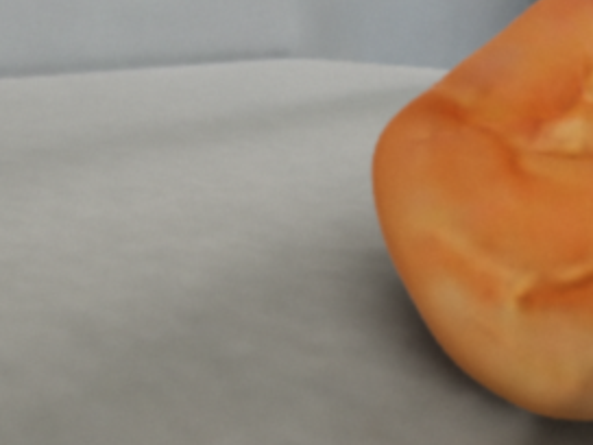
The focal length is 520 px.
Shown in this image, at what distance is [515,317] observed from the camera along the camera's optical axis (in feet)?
0.21

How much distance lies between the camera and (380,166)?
83mm

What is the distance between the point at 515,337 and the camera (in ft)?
0.21

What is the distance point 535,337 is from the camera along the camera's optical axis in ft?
0.21

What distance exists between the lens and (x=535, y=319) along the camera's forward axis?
0.207ft

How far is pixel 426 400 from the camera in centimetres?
7.3

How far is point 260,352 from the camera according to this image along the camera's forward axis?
0.09 m

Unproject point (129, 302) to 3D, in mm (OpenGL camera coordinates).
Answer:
(-29, -18, -114)

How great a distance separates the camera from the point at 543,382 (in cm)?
6.2

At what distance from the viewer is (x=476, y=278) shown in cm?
6.9

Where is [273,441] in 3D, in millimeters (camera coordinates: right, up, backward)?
(-2, -30, -69)
